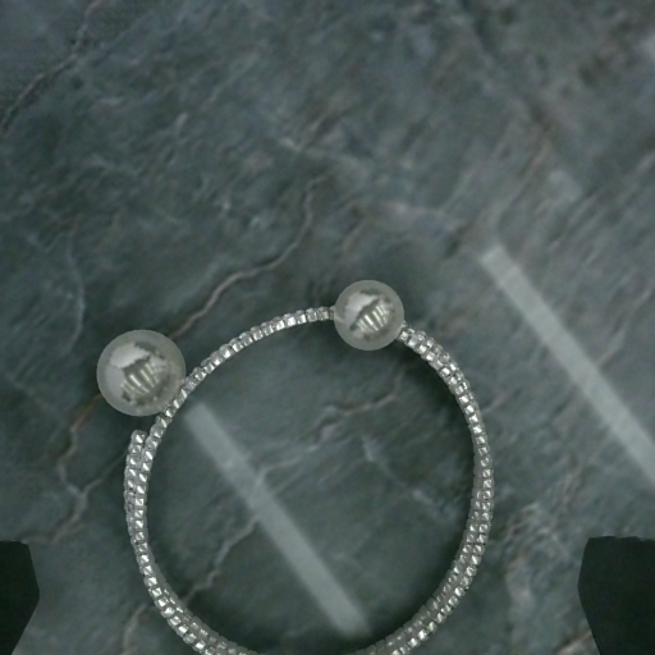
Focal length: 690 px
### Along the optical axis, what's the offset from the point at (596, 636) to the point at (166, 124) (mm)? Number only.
25

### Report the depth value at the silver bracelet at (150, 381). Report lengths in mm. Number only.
111

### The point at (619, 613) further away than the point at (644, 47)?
Nope

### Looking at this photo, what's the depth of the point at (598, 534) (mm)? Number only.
125

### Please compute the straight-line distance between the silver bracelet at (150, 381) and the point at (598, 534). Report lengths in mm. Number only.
84

